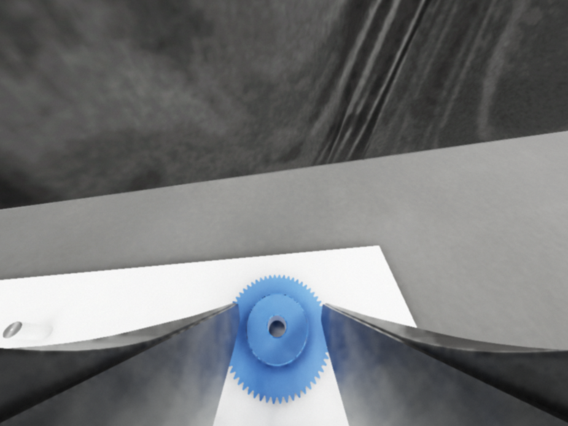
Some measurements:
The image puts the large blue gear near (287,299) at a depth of 11 centimetres.
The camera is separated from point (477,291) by 14 centimetres.
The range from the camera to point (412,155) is 24 centimetres.
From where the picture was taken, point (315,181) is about 21 centimetres away.
